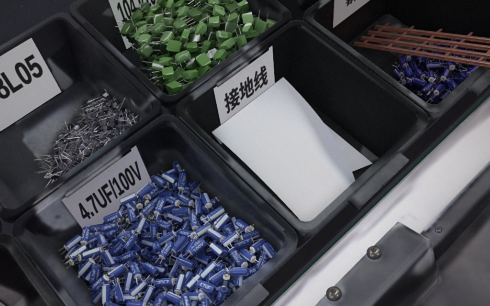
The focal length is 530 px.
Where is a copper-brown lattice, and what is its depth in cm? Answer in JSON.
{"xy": [462, 43], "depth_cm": 38.1}
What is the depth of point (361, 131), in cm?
39.2
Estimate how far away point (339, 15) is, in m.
0.41
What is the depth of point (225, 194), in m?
0.34
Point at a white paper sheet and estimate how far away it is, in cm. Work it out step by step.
Location: (270, 144)
Edges: (260, 177), (322, 120)
Size in pixels = sqrt((322 - 260)**2 + (177 - 120)**2) = 84 px
True size ~ 5.7 cm
Depth = focal length * true size / size in pixels = 530 * 5.7 / 84 = 36.0 cm
